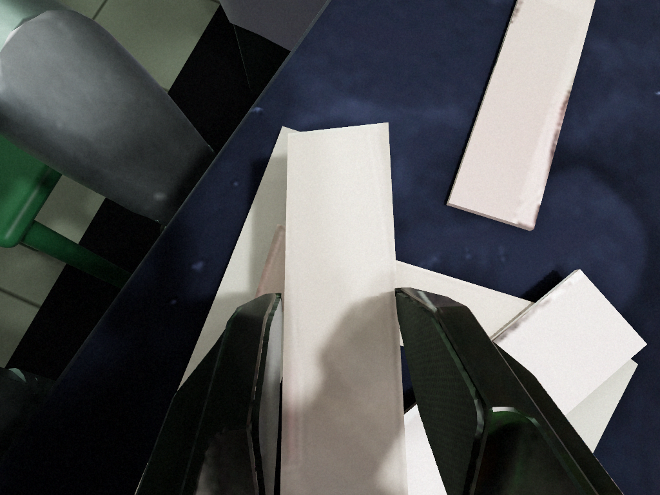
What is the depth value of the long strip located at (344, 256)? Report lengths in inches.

~4.1 in

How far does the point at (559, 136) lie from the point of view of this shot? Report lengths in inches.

~6.0 in

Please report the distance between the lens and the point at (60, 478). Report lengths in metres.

~0.119 m

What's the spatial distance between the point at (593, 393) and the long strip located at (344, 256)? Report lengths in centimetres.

~10.2 cm

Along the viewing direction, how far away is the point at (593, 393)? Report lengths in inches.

~5.1 in

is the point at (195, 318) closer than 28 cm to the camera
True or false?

true

